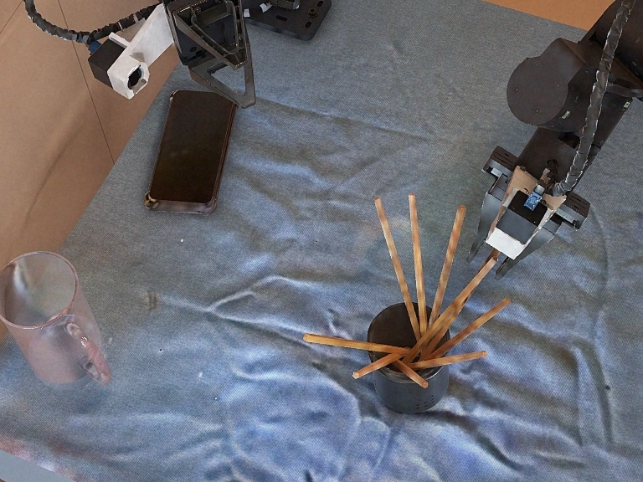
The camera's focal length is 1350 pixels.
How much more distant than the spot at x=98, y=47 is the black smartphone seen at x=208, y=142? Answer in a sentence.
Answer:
The gap is 0.31 m.
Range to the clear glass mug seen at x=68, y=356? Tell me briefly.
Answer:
Looks like 1.36 m.
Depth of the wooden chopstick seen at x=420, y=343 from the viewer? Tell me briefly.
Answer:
Roughly 1.32 m from the viewpoint.
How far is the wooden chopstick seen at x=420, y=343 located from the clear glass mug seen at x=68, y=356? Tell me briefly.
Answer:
About 0.35 m.
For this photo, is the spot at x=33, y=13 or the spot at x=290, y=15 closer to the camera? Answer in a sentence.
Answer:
That would be the spot at x=33, y=13.
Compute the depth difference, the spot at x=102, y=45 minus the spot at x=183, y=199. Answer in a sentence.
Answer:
My estimate is -0.29 m.
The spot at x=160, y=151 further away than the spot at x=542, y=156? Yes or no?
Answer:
yes
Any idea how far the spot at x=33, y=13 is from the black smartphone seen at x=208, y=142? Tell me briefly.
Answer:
Roughly 0.36 m.
